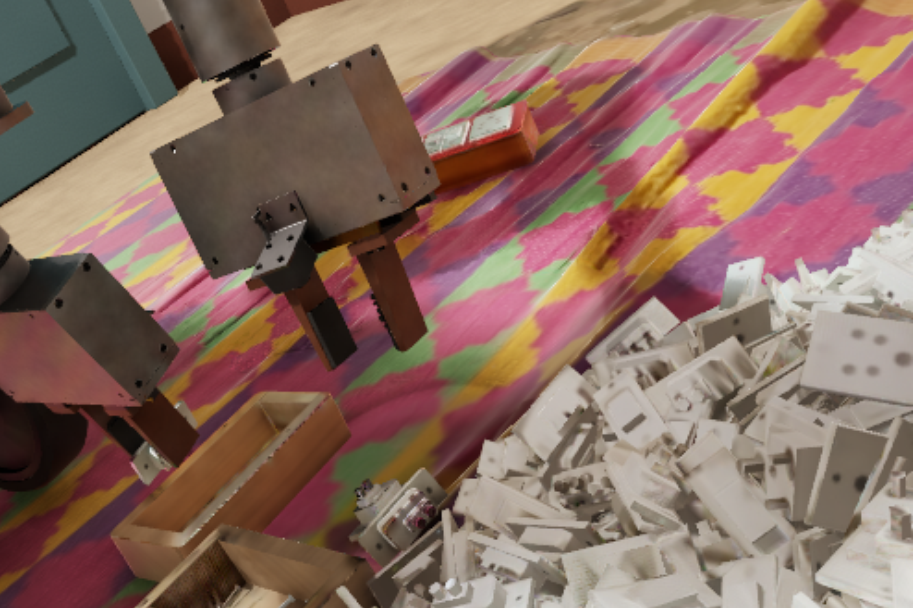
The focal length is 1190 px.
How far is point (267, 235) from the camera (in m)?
0.65
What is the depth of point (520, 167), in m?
1.18
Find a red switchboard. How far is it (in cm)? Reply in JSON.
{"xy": [481, 146], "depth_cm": 117.6}
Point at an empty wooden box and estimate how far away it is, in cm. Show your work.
Position in the image: (250, 494)
Endpoints: (138, 576), (330, 393)
Size in the image = √((330 − 138)² + (576 − 393)²) = 265 px
Real size ≈ 17.8 cm
Distance from the camera = focal length × real size / size in the image = 1190 × 17.8 / 265 = 79.9 cm
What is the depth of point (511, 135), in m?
1.16
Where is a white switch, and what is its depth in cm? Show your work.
Position in the image: (407, 518)
Endpoints: (370, 555), (436, 482)
Size in the image = √((436 − 370)² + (555 − 482)²) = 98 px
Real size ≈ 5.6 cm
Distance from the camera = focal length × real size / size in the image = 1190 × 5.6 / 98 = 68.0 cm
